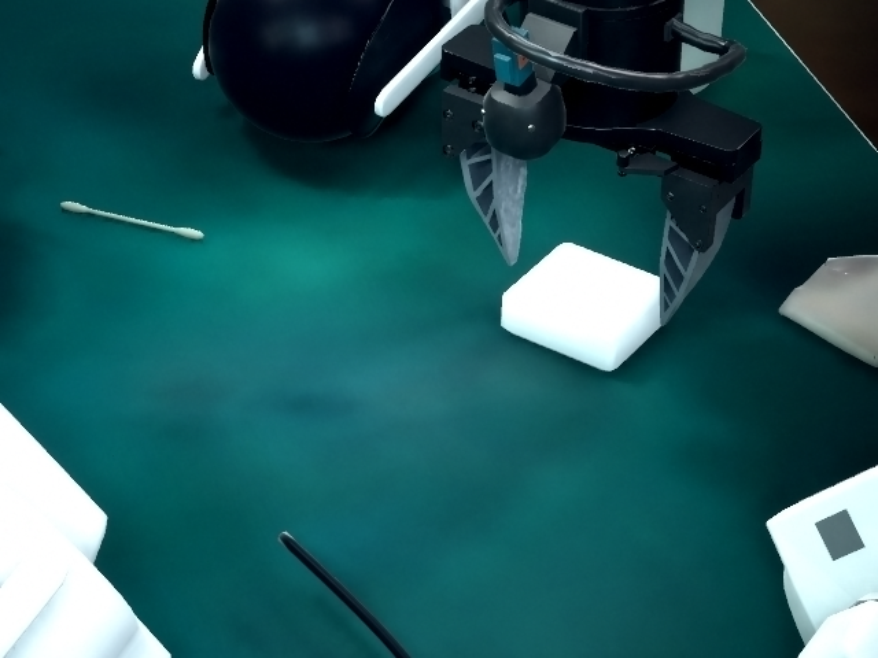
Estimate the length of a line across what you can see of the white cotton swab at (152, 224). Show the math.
Physical size ≈ 7.1 cm
Opposite edges: (60, 204), (203, 236)
Size in the image = √((203 − 60)² + (236 − 204)²) = 147 px
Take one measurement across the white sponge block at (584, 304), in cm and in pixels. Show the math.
Physical size ≈ 6.2 cm
Opposite edges: (520, 278), (653, 332)
Size in the image = √((653 − 520)² + (332 − 278)²) = 144 px
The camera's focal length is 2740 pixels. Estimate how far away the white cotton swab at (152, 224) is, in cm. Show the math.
Distance from the camera = focal length × physical size ÷ size in the image = 2740 × 7.1 ÷ 147 = 132.3 cm
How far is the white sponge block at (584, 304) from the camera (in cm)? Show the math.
Distance from the camera = focal length × physical size ÷ size in the image = 2740 × 6.2 ÷ 144 = 118.0 cm
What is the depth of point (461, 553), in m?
1.075
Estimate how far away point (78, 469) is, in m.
1.111
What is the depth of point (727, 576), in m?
1.067
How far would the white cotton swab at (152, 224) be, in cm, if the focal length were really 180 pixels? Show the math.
Distance from the camera = focal length × physical size ÷ size in the image = 180 × 7.1 ÷ 147 = 8.7 cm
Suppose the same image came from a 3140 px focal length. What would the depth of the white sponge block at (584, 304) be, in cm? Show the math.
Distance from the camera = focal length × physical size ÷ size in the image = 3140 × 6.2 ÷ 144 = 135.2 cm
